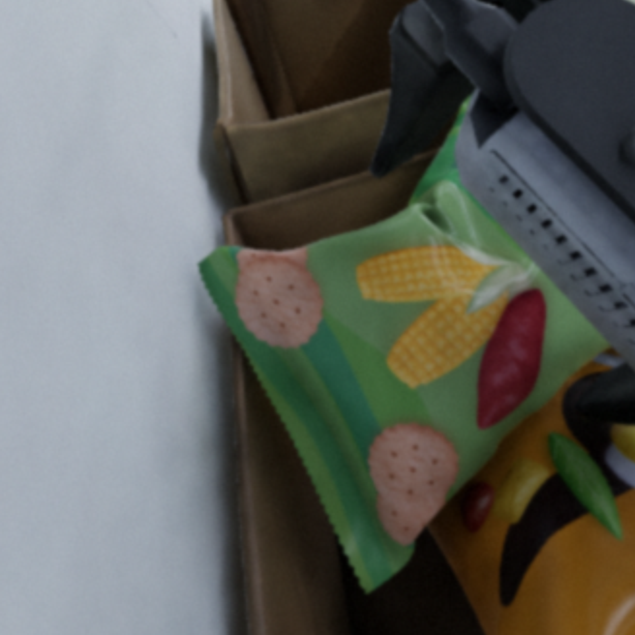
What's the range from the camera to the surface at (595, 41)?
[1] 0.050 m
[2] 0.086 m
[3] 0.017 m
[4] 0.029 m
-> 2
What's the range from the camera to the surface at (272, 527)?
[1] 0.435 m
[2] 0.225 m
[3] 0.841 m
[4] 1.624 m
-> 2
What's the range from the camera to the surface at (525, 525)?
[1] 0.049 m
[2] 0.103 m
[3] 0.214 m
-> 3
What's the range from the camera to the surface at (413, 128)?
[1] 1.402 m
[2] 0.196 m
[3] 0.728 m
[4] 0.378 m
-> 2
